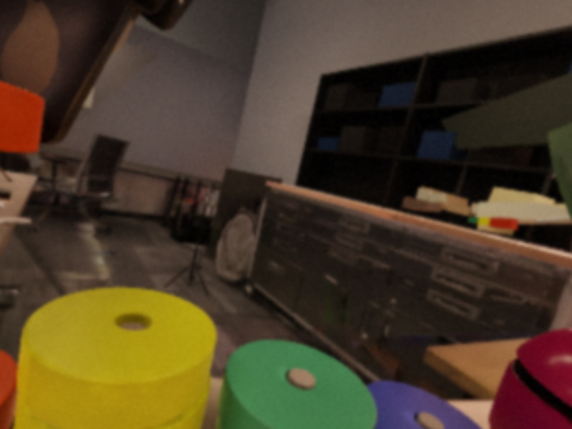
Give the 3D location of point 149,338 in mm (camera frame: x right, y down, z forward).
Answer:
(-28, 25, 60)

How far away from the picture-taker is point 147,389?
5.0 centimetres

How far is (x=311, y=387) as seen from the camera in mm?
75

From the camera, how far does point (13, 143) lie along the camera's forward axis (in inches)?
1.88

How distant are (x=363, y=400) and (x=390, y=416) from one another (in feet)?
0.067

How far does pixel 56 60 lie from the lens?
0.065 m

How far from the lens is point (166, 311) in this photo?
7.2cm

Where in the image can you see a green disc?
(277, 415)

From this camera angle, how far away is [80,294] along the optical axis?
0.228 feet

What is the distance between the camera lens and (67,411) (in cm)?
4.6

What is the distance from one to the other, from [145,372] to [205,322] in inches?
0.87

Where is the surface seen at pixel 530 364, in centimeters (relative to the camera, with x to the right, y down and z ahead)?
(6.8, 4.4, 9.8)

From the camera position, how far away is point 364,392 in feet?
0.262
